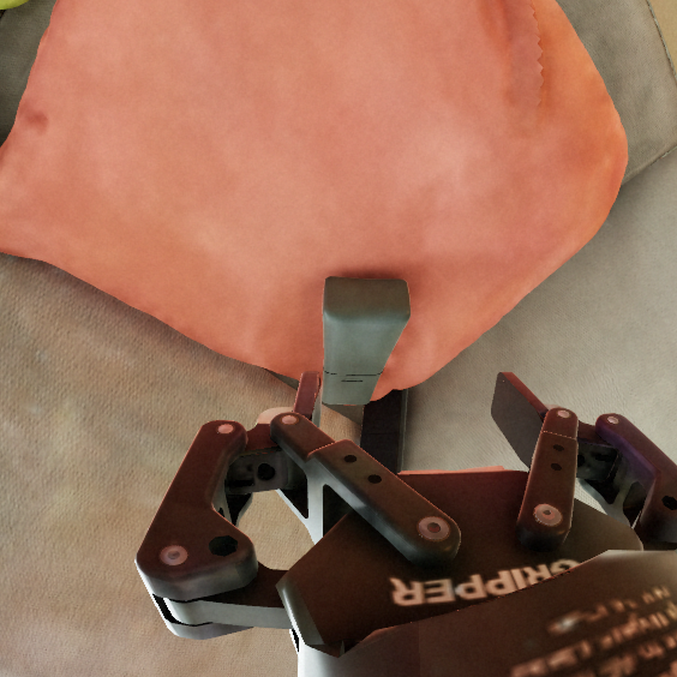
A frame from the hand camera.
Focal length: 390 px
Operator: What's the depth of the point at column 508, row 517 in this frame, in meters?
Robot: 0.076 m
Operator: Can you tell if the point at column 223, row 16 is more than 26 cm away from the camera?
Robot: no
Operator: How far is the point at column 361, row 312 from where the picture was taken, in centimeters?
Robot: 19.9 cm
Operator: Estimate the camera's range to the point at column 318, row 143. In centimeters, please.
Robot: 15.6 cm
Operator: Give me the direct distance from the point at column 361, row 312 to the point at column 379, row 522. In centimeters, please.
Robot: 13.6 cm
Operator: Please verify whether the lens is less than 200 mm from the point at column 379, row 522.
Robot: yes
